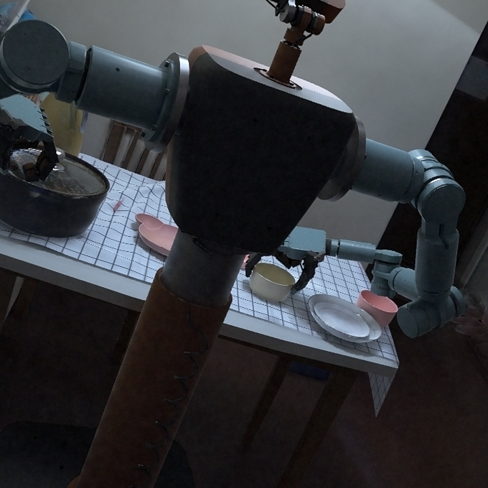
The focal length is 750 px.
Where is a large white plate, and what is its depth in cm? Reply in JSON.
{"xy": [311, 301], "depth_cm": 186.9}
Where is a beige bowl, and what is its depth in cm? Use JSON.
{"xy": [270, 285], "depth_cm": 180.8}
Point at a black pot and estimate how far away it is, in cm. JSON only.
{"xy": [26, 206], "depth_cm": 159.1}
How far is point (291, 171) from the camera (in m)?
1.281
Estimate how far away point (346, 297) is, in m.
2.059
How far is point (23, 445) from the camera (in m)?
1.724
